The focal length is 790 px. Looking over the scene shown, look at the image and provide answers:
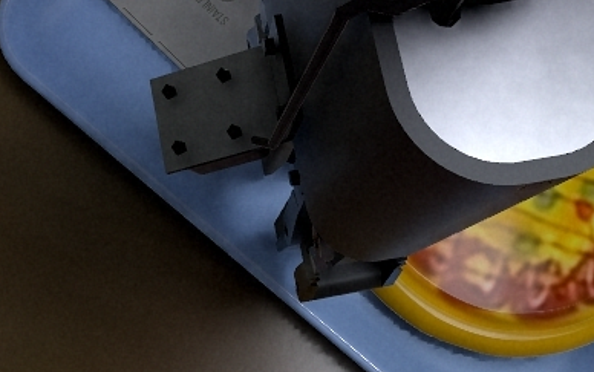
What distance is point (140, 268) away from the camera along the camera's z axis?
337 mm

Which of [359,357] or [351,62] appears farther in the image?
[359,357]

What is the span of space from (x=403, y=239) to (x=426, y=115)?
0.06m

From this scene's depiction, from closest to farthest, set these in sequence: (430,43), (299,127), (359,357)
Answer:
(430,43) < (299,127) < (359,357)

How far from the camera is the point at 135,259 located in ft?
1.11

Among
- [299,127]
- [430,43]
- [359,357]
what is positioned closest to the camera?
[430,43]

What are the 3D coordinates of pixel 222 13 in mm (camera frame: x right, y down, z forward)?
(-34, -80, 367)

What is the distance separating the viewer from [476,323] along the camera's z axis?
1.102ft

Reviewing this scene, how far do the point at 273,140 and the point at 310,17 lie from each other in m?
0.03

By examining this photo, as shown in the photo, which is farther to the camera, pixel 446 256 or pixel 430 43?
pixel 446 256

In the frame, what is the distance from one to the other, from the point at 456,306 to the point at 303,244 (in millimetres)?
100

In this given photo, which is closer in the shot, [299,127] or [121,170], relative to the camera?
[299,127]

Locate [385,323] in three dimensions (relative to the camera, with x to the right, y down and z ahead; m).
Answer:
(0.038, 0.060, 0.346)

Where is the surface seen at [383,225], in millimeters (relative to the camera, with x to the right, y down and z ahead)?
(18, 8, 168)

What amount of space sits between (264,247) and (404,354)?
7.6 cm

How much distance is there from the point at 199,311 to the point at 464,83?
9.10 inches

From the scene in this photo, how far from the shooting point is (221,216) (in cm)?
34.0

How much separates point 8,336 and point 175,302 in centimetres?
6.9

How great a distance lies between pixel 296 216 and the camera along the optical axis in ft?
0.82

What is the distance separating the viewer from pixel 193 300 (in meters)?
0.34

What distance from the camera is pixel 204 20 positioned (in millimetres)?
364

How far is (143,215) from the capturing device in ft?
1.13

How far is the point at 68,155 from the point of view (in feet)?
1.13
